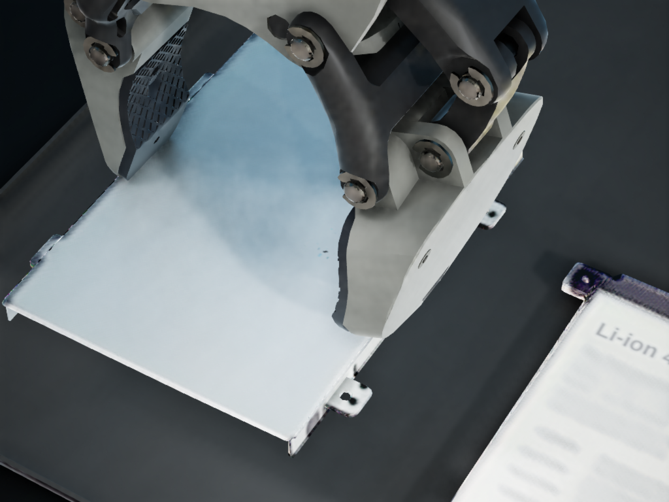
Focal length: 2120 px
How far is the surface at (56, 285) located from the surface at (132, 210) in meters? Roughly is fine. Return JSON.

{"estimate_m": 0.03}

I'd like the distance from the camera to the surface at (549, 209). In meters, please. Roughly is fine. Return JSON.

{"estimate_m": 0.54}

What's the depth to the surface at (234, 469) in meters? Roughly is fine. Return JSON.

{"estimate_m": 0.48}

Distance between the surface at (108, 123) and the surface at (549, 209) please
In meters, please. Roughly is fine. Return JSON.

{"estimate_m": 0.13}

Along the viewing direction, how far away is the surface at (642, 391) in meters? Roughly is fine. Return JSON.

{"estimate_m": 0.49}

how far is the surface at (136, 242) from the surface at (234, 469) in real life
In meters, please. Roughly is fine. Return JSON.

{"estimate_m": 0.06}

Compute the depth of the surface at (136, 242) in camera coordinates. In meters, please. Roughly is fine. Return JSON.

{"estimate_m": 0.46}

